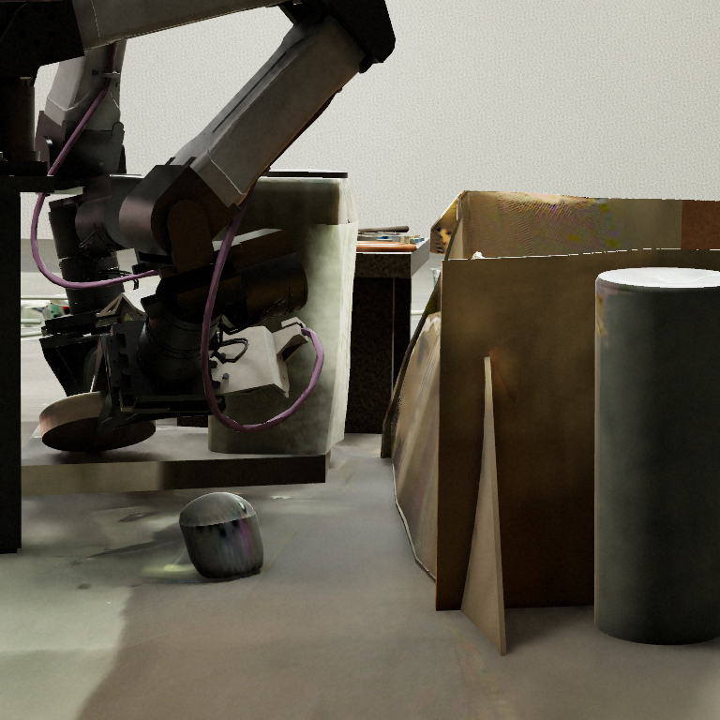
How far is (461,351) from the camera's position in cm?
143.3

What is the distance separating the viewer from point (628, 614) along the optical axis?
4.530 ft

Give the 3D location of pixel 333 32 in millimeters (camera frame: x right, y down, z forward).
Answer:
(-22, -269, 1677)

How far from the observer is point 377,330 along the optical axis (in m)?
2.162

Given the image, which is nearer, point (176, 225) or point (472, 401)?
point (472, 401)

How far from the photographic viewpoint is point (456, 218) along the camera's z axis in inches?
83.57

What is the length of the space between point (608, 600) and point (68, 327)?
820 millimetres

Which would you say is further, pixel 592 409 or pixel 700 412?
pixel 592 409

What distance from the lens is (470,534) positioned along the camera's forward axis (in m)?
1.447

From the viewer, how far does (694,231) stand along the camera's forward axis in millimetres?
2072

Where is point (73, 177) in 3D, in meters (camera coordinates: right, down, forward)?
(-0.281, -0.179, 2.001)

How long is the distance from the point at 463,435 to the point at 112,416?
408 millimetres

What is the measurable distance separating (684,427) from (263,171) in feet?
1.635

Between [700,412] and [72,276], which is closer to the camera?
[700,412]

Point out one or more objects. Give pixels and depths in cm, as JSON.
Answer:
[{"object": "orange handled scissors", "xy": [391, 246], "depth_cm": 213.2}]

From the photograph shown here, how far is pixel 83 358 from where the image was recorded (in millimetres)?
2015

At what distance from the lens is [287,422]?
186.9 cm

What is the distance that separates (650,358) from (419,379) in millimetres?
644
